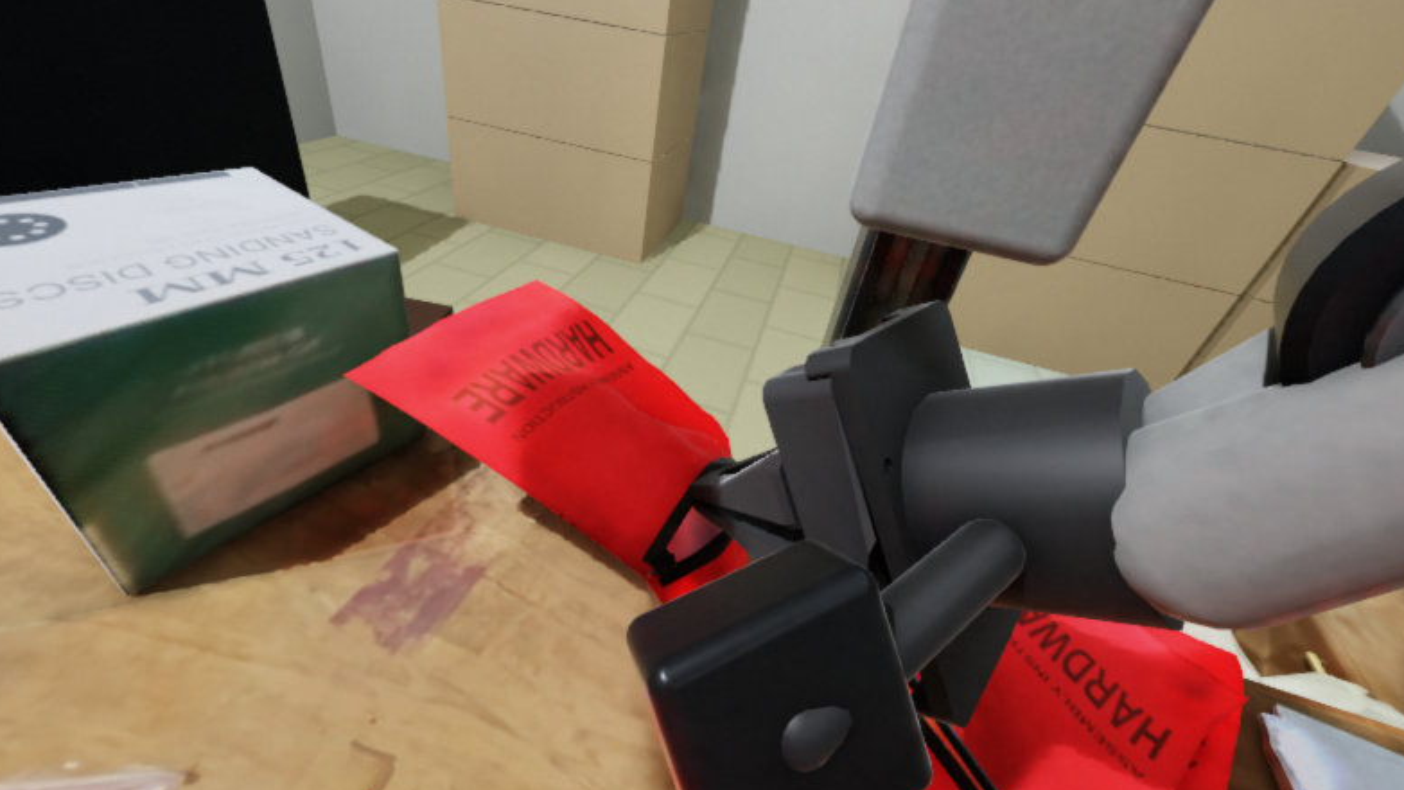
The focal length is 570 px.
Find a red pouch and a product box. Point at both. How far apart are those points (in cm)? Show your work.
Red pouch: pixel (580, 419), depth ~ 24.9 cm
Product box: pixel (87, 334), depth ~ 21.0 cm
Offset across the image ~ 17.9 cm
Depth offset = 24.9 - 21.0 = 3.9 cm
Total distance = sqrt(offset across the image**2 + depth offset**2) = sqrt(17.9**2 + 3.9**2) = 18.3 cm
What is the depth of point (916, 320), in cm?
16.2
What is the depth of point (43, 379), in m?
0.206
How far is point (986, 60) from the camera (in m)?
0.371
